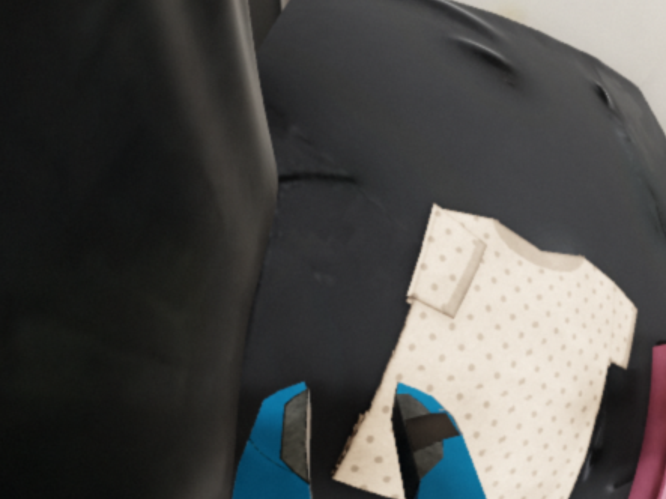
* **nearest to cam (point (576, 149)|point (456, 56)):** Point (576, 149)
* **point (572, 456) distance from lens:** 23.8 cm
* **point (340, 45) depth value:** 48.0 cm
* **point (546, 197) camera depth:** 37.6 cm
* **camera-to-point (99, 277) distance:** 9.1 cm
* **point (550, 384) observed depth:** 27.9 cm
* **straight-line distance point (572, 456) to point (99, 277):** 48.9 cm
